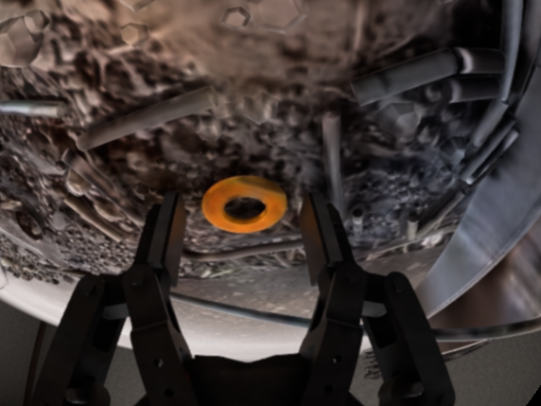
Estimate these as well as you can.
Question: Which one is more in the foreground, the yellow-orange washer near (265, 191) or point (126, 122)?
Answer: point (126, 122)

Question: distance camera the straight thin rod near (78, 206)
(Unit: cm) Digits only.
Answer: 11.7

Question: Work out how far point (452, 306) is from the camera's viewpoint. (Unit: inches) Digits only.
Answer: 7.6

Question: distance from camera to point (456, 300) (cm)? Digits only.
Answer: 18.6

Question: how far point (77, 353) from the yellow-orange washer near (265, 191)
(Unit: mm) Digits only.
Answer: 96

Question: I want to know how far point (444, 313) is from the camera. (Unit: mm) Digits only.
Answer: 212

